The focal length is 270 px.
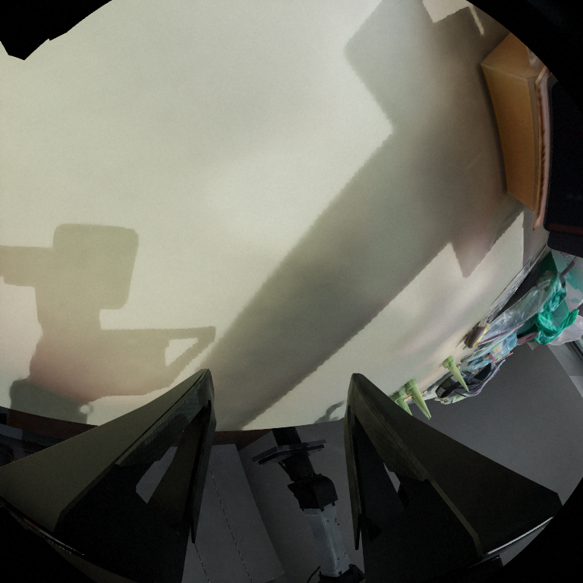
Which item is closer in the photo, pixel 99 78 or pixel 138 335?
pixel 99 78

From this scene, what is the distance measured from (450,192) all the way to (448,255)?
7.9 centimetres

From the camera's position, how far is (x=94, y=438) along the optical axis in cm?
4.2

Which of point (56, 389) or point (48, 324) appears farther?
point (56, 389)

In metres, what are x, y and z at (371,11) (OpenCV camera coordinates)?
(0.035, -0.123, 0.072)

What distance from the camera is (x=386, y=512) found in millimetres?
63

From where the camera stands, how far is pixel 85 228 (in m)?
0.100

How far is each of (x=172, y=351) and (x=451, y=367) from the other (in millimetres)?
604

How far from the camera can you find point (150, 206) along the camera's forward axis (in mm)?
108

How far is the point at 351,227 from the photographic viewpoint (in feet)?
0.536

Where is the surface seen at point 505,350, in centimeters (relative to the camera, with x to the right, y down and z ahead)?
(79.4, 21.9, 78.7)

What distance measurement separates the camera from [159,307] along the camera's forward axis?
0.151 m

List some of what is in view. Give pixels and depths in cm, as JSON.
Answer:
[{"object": "clear plastic film", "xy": [518, 275], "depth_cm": 38.6}, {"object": "green plastic bag", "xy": [559, 313], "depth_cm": 38.2}]

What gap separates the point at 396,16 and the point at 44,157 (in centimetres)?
16.7

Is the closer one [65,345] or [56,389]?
[65,345]

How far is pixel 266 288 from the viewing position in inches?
6.86

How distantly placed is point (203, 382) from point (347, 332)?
7.58 inches

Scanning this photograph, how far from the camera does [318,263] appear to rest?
0.176 meters
